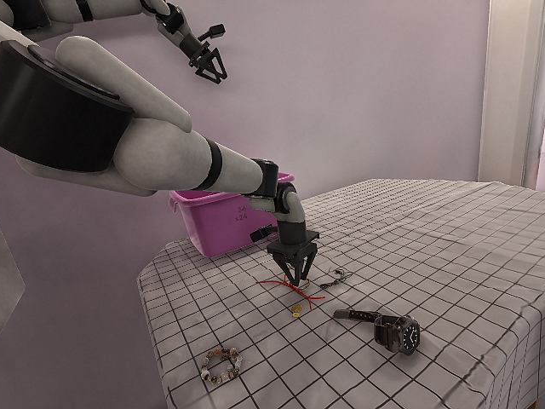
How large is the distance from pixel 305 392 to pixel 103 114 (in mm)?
393

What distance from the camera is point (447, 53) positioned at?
5.311 ft

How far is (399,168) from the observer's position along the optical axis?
156.7cm

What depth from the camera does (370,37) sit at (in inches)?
50.74

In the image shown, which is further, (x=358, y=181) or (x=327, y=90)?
(x=358, y=181)

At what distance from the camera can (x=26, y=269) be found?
77.2cm

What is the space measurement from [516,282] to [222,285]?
59.8cm

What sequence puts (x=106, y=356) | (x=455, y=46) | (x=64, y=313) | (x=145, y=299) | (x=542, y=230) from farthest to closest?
1. (x=455, y=46)
2. (x=106, y=356)
3. (x=64, y=313)
4. (x=542, y=230)
5. (x=145, y=299)

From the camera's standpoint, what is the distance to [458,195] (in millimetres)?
995

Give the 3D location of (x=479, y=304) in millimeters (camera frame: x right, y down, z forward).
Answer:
(363, 175, 473)

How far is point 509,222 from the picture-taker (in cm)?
74.9

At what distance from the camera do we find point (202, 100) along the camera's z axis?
945 millimetres

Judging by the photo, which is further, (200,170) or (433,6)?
(433,6)

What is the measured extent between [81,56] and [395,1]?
1629 millimetres

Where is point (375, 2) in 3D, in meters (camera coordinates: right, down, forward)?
(0.485, -0.949, 1.271)

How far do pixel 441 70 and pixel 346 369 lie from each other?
184.5 cm

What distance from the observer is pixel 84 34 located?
754 millimetres
